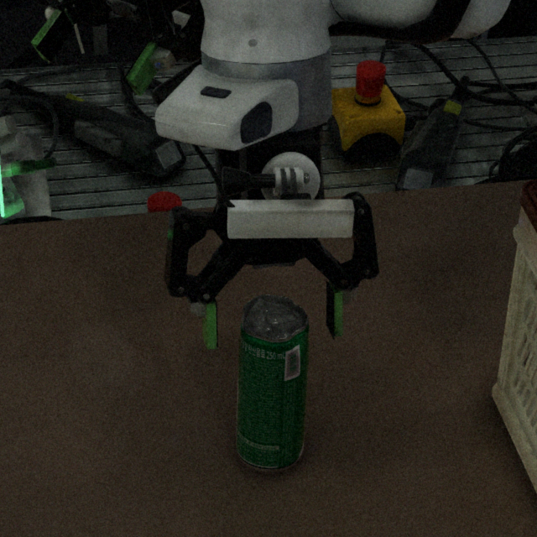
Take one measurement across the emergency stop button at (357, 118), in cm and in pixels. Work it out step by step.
Actual span ≈ 8.7 cm
Edge pixels: (330, 134), (395, 98)
Apparent span = sqrt((395 - 330)^2 + (134 - 98)^2) = 74 px
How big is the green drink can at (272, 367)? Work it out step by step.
Actual span ≈ 13.9 cm
Edge pixels: (270, 472), (275, 295)
Apparent span = sqrt((275 - 270)^2 + (472 - 295)^2) = 177 px
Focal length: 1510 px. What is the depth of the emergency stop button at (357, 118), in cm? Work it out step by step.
Depth = focal length * actual span / apparent span = 1510 * 8.7 / 74 = 177.5 cm
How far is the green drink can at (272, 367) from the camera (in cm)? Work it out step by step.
Depth = focal length * actual span / apparent span = 1510 * 13.9 / 177 = 118.6 cm
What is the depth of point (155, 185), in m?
1.679
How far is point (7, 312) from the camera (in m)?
1.299
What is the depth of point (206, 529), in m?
1.110
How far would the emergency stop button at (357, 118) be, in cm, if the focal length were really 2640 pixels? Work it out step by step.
Depth = focal length * actual span / apparent span = 2640 * 8.7 / 74 = 310.4 cm
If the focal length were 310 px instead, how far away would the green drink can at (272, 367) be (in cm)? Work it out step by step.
Depth = focal length * actual span / apparent span = 310 * 13.9 / 177 = 24.3 cm
